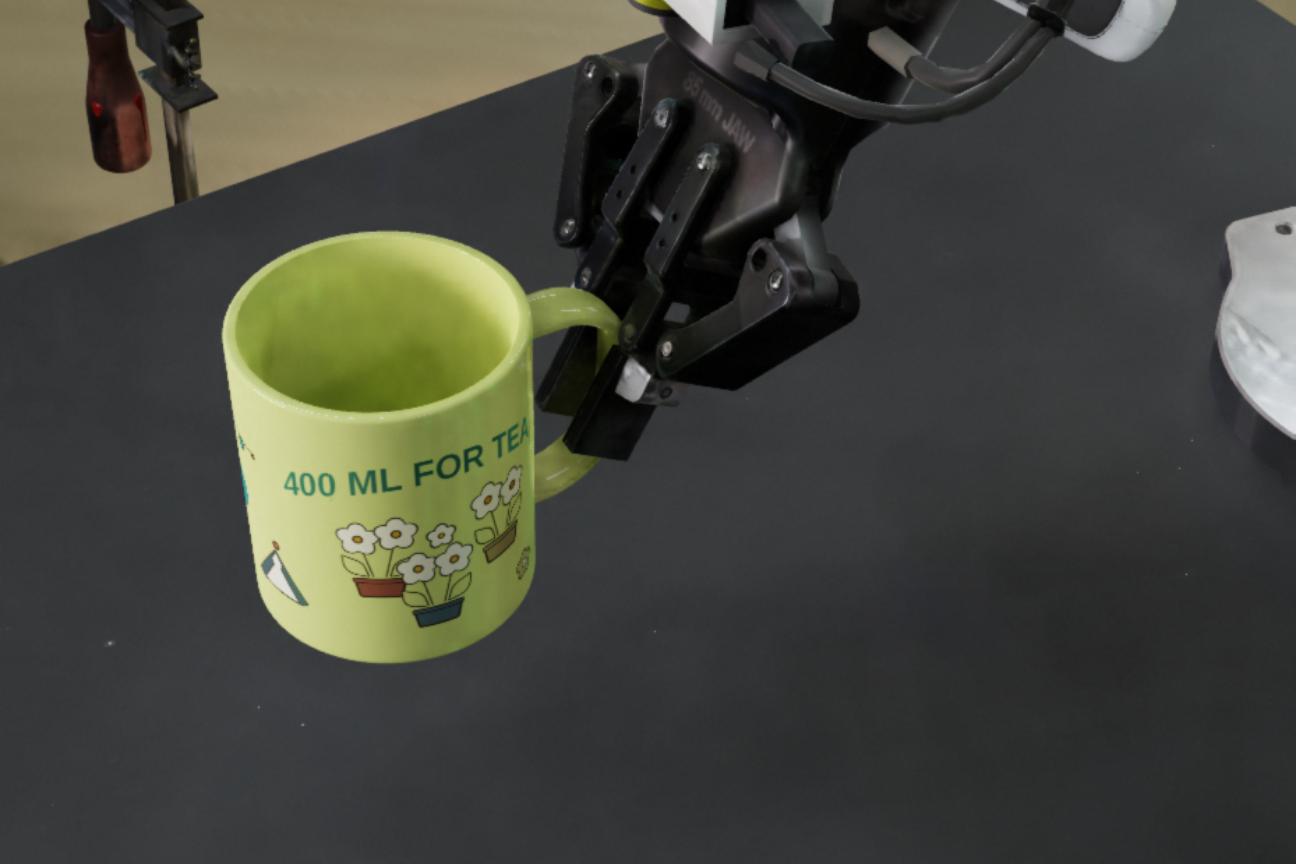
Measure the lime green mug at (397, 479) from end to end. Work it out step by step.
Real size ≈ 12.5 cm
Endpoints: (369, 662), (436, 236)
Apparent size = √((436 − 369)² + (662 − 236)²) = 431 px
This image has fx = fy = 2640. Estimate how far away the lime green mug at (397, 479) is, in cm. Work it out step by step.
Distance from the camera = focal length × real size / apparent size = 2640 × 12.5 / 431 = 76.6 cm
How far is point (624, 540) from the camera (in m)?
0.917
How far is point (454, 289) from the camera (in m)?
0.769
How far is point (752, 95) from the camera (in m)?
0.718
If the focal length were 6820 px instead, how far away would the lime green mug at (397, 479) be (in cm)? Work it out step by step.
Distance from the camera = focal length × real size / apparent size = 6820 × 12.5 / 431 = 197.8 cm
